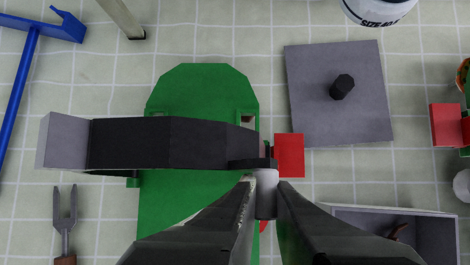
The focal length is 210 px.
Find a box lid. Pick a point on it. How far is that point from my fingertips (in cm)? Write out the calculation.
Where the fingertips would meet: at (265, 189), depth ~ 11.0 cm
Box lid: at (316, 74), depth ~ 24.3 cm
Forward = object depth - fingertip depth = 24.3 - 11.0 = 13.3 cm
Right of the fingertips ~ 6.2 cm
Down from the fingertips ~ -11.5 cm
Total distance = sqrt(forward**2 + right**2 + down**2) = sqrt(13.3**2 + 6.2**2 + (-11.5)**2) = 18.6 cm
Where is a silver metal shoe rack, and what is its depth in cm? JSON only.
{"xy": [128, 29], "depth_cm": 23.5}
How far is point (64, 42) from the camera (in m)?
0.25
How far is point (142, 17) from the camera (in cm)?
26.0
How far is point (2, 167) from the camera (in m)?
0.23
